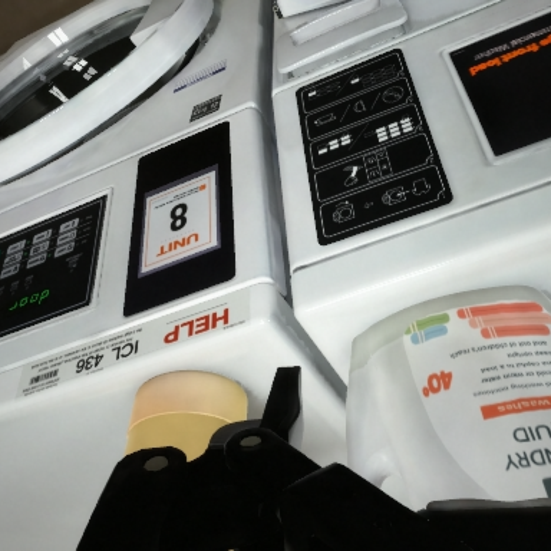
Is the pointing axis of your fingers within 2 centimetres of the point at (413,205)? nope
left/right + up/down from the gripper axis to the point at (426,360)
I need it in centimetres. right 3 centimetres, then down 7 centimetres
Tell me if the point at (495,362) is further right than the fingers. yep
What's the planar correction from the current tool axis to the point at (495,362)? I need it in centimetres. right 7 centimetres, then down 7 centimetres
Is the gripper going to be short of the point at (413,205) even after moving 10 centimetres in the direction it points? yep
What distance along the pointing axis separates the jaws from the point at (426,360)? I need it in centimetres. 17 centimetres
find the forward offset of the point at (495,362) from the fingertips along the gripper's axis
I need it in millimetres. 149 millimetres
